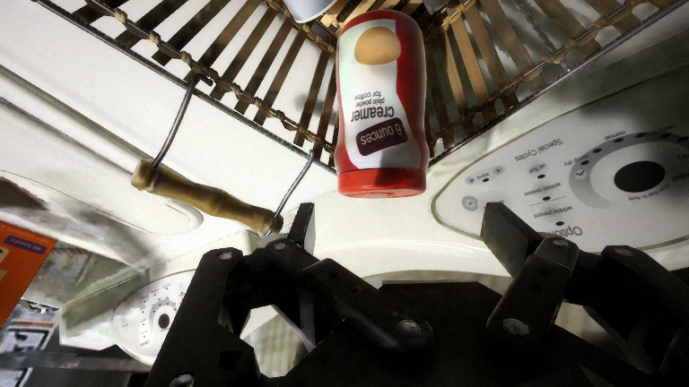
The red-lidded container near column 392, row 123 lies at roughly 20.4 cm from the camera.
Pixel column 513, row 204 is farther from the camera than the slatted basket near column 252, row 217 by 7.4 cm.
When pixel column 594, row 188 and pixel column 502, row 116 are compared by camera distance, the farther is pixel column 594, row 188.
The z-distance from the camera to pixel column 340, row 380 is 6.9 cm.
Relative to the camera, pixel column 532, row 150 sits at a depth of 31.3 cm.
